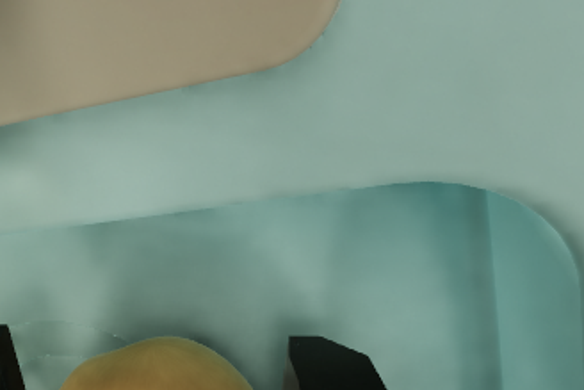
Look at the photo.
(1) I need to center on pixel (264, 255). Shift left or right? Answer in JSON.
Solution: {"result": "right"}
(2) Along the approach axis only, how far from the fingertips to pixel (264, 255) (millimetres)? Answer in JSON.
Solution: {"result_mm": 24}
